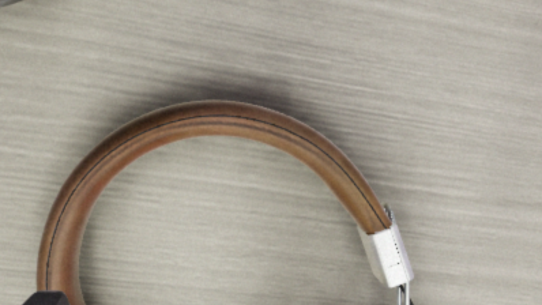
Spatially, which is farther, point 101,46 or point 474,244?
point 474,244

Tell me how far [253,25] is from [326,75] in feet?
0.13

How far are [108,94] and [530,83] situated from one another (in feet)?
0.66

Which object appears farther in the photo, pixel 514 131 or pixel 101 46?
pixel 514 131

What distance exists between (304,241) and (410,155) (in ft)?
0.22

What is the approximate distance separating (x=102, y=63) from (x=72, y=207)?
0.218ft

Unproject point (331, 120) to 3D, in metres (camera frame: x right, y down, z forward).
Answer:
(0.029, -0.015, 0.334)

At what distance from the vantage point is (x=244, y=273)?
1.119 feet

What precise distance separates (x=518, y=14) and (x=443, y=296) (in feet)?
0.47

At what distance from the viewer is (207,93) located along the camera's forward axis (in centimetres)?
32.6

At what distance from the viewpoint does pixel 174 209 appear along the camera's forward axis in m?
0.33

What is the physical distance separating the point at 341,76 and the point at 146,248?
0.395 feet

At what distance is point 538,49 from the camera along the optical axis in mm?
340

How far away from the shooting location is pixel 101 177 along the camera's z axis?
0.964 feet

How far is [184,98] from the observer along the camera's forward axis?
32.5cm

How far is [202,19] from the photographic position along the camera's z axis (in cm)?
32.0

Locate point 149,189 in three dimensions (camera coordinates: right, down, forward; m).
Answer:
(-0.055, 0.017, 0.330)

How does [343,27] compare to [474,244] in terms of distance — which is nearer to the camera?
[343,27]

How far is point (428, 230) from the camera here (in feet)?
1.14

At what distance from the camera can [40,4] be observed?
0.31 metres

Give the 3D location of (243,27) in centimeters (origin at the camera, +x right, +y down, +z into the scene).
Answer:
(-1.2, -5.6, 32.3)
